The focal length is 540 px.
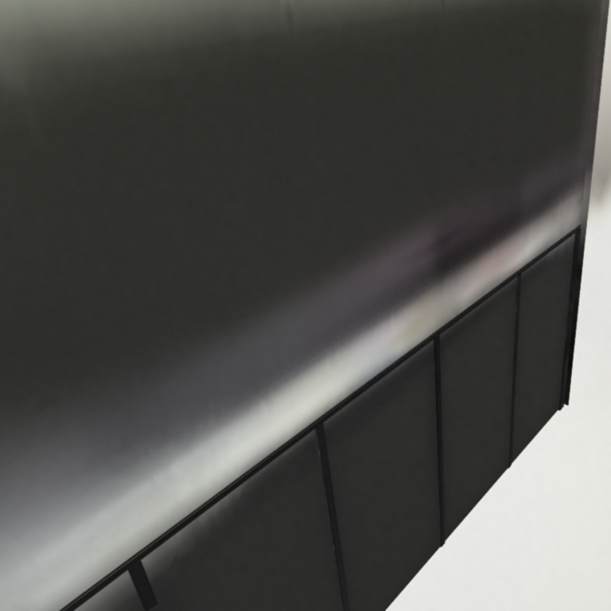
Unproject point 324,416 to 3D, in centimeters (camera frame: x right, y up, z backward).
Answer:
(5.8, -32.8, -158.4)

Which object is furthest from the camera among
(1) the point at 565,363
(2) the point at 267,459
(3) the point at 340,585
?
(1) the point at 565,363

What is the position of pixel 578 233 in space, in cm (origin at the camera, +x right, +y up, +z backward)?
(134.5, 35.4, -263.8)

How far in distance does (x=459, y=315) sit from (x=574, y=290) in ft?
3.71

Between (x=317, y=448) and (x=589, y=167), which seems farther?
(x=589, y=167)

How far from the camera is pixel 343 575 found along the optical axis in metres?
1.87

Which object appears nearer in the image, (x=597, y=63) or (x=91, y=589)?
(x=91, y=589)

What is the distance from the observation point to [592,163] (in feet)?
8.19

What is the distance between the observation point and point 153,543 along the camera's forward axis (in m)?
1.25

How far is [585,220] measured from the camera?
2.62m

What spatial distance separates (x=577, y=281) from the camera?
2.77 metres

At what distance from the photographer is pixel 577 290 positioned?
2794mm

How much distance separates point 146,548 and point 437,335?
1.18 metres

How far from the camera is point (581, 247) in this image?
2.69 metres

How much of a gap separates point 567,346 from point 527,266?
0.85 metres

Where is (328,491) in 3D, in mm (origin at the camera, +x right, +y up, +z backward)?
(71, -583, -1681)

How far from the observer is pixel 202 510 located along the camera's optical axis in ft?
4.36

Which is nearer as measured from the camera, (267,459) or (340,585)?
(267,459)

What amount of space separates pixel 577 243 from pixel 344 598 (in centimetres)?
196.7

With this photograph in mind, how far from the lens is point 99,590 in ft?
3.85

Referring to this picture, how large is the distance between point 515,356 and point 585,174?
3.049ft

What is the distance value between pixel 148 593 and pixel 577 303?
2.48 meters

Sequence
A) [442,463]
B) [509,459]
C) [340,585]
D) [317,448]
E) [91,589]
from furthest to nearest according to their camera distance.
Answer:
[509,459], [442,463], [340,585], [317,448], [91,589]
